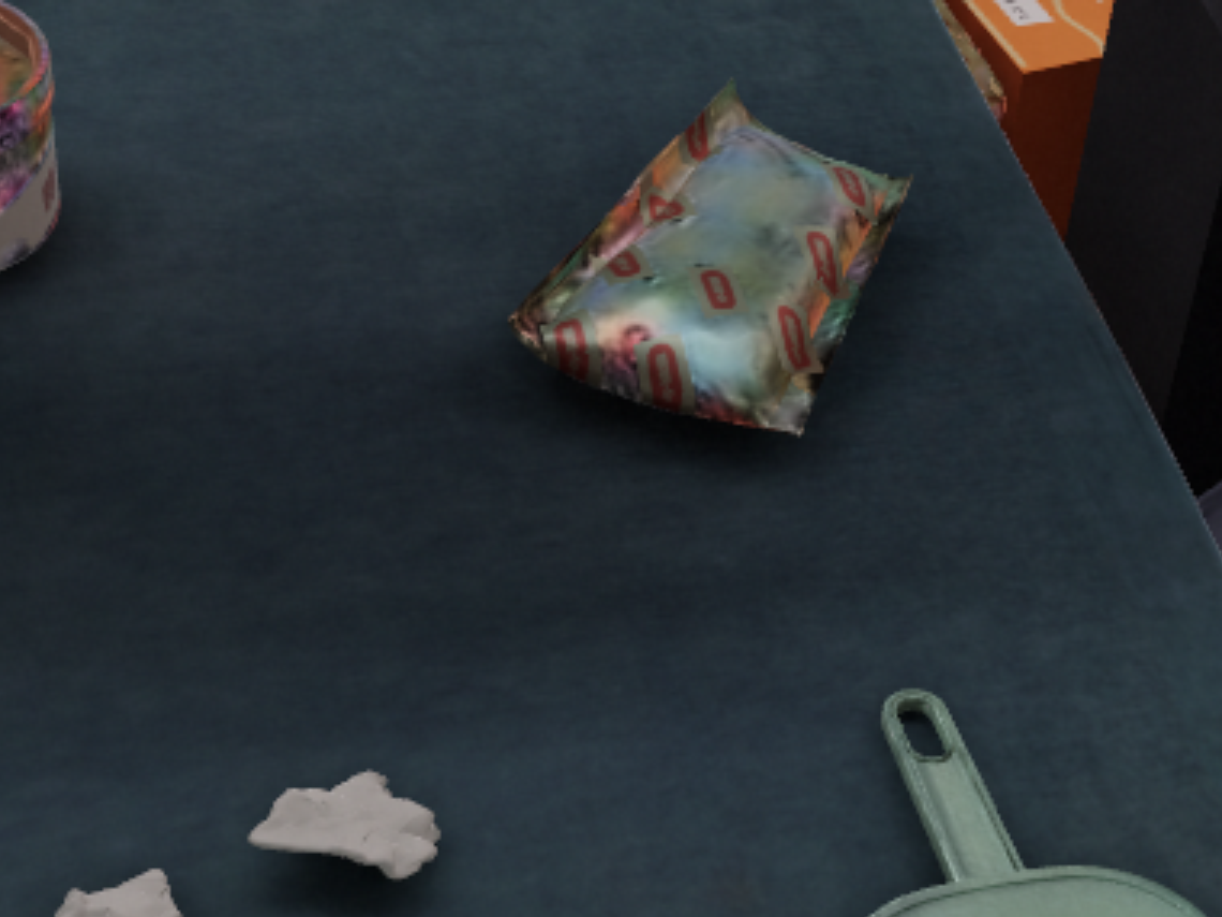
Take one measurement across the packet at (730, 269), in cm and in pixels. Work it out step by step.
Physical size ≈ 9.2 cm
Endpoints: (614, 207), (845, 331)
Size in the image = √((845 − 614)² + (331 − 207)²) = 262 px
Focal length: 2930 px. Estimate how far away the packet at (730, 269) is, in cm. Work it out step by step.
Distance from the camera = focal length × physical size ÷ size in the image = 2930 × 9.2 ÷ 262 = 102.9 cm
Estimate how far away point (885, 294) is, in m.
1.050
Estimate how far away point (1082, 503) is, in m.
0.981
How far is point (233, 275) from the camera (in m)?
1.026
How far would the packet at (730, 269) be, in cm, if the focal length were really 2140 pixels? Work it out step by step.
Distance from the camera = focal length × physical size ÷ size in the image = 2140 × 9.2 ÷ 262 = 75.1 cm
